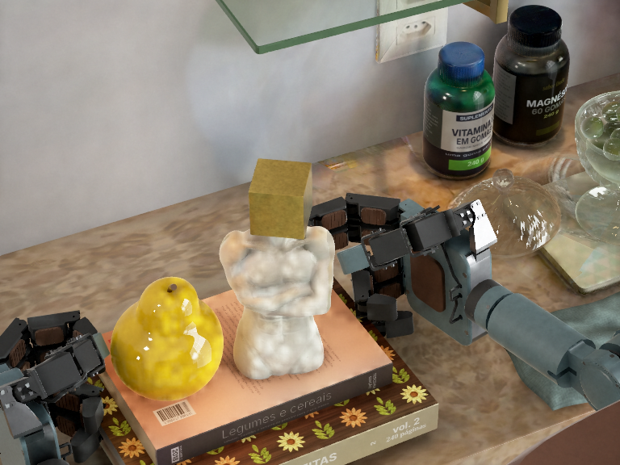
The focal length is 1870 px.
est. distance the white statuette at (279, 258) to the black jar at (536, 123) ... 0.50 m
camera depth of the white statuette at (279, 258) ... 1.55 m
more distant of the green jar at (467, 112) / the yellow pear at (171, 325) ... the green jar
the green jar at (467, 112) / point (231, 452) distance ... 0.48 m
